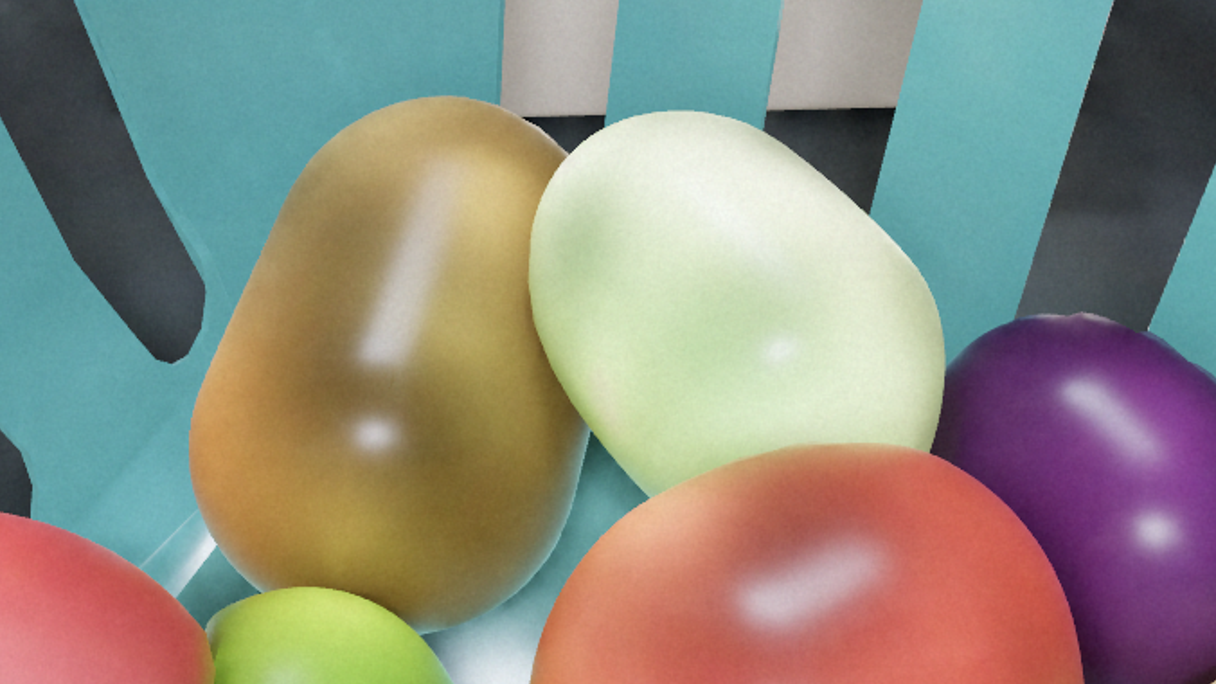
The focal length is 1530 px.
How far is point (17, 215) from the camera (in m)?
0.148
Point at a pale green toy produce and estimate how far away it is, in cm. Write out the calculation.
Position in the image: (695, 344)
Edge pixels: (534, 324), (913, 263)
Size in the image = sqrt((913 - 534)^2 + (324 - 263)^2) = 384 px
Real size ≈ 3.6 cm
Depth = focal length * real size / size in the image = 1530 * 3.6 / 384 = 14.3 cm
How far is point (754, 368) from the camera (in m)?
0.130
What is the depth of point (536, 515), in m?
0.146
